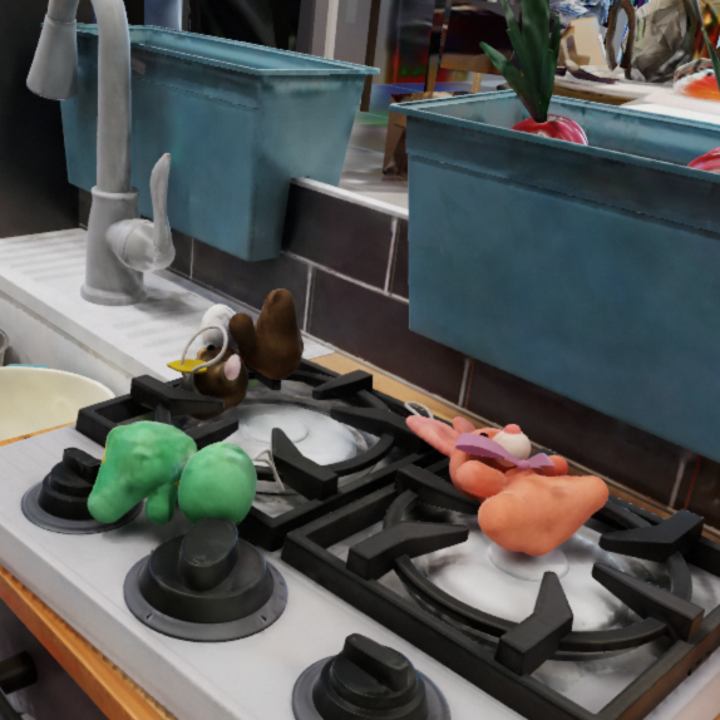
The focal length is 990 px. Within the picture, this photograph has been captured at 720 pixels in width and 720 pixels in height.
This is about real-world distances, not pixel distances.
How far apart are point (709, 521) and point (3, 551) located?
315 mm

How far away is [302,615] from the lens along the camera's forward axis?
35.3cm

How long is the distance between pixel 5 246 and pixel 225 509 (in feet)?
1.604

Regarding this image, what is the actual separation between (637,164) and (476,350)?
0.136 metres

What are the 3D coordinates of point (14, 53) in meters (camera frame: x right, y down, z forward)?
(-0.268, -0.238, 0.749)

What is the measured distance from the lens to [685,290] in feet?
1.368

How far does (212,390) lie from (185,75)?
25.3 centimetres

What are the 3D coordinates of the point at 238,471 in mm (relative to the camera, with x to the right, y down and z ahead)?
(-46, 43, 375)

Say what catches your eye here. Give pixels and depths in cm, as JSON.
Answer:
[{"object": "gray faucet spout", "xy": [60, 58], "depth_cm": 68.2}, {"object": "green plush toy", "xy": [226, 468], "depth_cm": 37.2}, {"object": "pink plush toy", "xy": [498, 458], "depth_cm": 39.7}]

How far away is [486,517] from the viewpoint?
14.40 inches

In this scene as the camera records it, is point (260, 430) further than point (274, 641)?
Yes

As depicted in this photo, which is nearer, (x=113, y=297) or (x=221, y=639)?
(x=221, y=639)

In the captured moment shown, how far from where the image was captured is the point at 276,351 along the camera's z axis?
0.479 metres

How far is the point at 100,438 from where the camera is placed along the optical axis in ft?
1.485

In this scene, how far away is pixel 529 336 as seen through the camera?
482 millimetres

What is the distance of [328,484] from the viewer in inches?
16.00

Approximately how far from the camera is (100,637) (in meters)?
0.340

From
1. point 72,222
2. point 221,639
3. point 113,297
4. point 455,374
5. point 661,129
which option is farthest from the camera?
point 72,222
